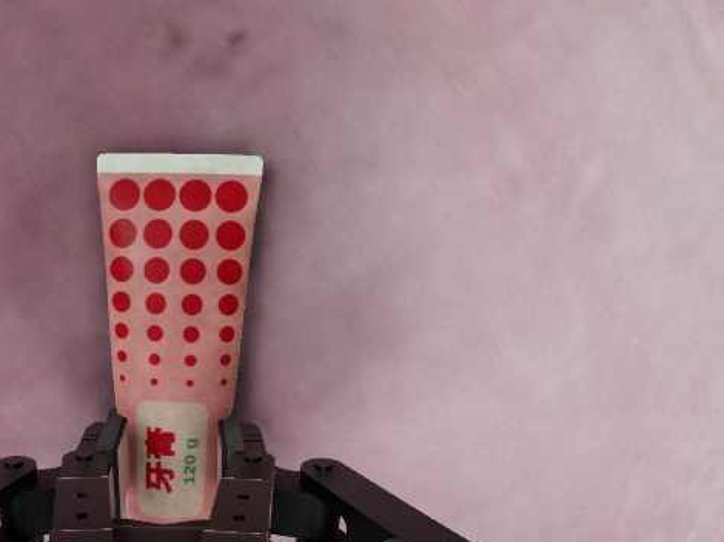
Prompt: am i right that the pink toothpaste tube at x=199, y=248 is further from camera than the spot at x=544, y=459
Return a boolean.
Response: false

Prompt: The spot at x=538, y=290 and the spot at x=74, y=504: which is further from the camera?
Response: The spot at x=538, y=290 is the farther one.

Prompt: Is the spot at x=344, y=143 less than 100 mm from the camera? Return a boolean.
Response: false

Prompt: Give me the depth of the spot at x=97, y=284.
Response: Estimated at 182 mm.

Prompt: Please report the distance between the lens and the spot at x=311, y=365.
Response: Approximately 205 mm.

Prompt: Along the viewing direction, how far away is the spot at x=687, y=444?
Response: Estimated at 262 mm.

Prompt: Can you measure the pink toothpaste tube at x=199, y=248 to the spot at x=74, y=504?
Response: 88 mm or so.

Prompt: Judging from the image, how far is the spot at x=538, y=290 from the spot at x=544, y=459?
Response: Estimated: 70 mm.

